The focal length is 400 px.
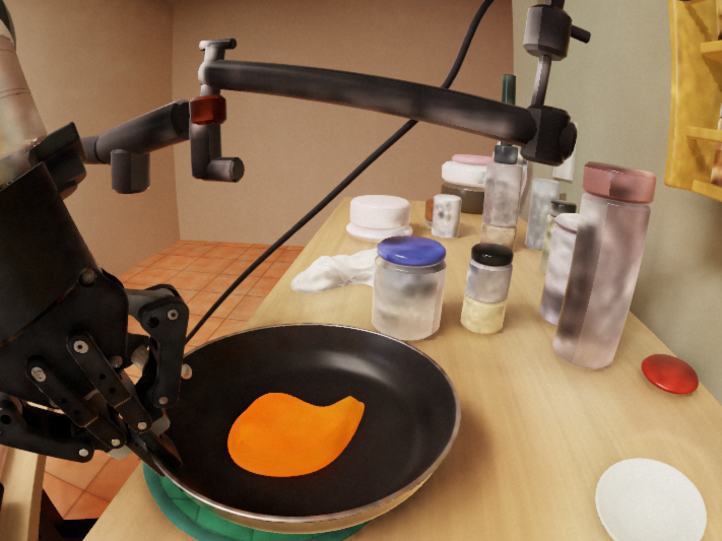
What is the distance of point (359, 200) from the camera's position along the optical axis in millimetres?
794

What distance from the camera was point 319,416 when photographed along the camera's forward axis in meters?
0.256

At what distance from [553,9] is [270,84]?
0.615 ft

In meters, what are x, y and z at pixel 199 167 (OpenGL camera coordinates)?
(-0.125, 0.079, -0.281)

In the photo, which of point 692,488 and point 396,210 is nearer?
point 692,488

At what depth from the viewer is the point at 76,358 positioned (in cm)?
13.5

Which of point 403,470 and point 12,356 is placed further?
point 403,470

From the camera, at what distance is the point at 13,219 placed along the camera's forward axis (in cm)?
9.6

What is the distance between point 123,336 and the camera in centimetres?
15.4

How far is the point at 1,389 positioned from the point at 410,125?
0.264m

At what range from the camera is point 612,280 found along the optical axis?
1.079 feet

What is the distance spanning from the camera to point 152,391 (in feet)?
0.554

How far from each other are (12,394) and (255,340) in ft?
0.704

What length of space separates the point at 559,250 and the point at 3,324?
497mm

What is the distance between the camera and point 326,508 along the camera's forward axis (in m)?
0.194

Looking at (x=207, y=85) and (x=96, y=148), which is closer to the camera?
(x=207, y=85)

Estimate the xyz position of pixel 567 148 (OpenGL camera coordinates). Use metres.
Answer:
(0.119, 0.067, -0.198)
